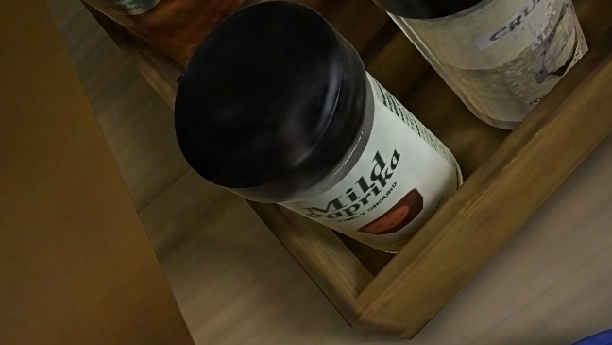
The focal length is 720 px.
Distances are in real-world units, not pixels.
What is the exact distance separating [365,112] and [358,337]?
122 mm

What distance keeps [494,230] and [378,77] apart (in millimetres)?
70

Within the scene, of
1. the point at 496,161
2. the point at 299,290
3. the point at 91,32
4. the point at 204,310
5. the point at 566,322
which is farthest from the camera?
the point at 91,32

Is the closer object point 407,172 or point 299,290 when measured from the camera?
point 407,172

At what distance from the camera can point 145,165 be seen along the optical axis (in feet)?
1.163

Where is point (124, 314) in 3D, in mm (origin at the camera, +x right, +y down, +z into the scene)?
(-388, 302, 1543)

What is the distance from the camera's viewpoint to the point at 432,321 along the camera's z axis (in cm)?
26.4

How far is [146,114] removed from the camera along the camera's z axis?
1.193 ft

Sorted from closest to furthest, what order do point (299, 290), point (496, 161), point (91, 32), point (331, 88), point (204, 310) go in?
point (331, 88) < point (496, 161) < point (299, 290) < point (204, 310) < point (91, 32)

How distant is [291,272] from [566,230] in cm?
11.0

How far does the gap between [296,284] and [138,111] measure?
0.436ft

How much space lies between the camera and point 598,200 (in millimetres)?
247

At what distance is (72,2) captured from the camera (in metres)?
0.417

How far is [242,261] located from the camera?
0.312 metres

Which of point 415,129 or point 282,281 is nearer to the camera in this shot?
point 415,129

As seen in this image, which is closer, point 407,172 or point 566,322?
point 407,172

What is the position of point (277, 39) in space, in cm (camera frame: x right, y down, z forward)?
(-0.7, -3.4, 18.5)

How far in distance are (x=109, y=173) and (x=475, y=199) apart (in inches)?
61.02

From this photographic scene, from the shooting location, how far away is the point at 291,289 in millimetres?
296

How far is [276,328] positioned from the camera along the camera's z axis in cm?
29.5

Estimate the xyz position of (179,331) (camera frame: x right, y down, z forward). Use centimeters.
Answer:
(-25.5, 32.0, 145.9)

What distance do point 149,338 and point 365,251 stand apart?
1.304 m

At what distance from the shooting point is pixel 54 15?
16.62 inches
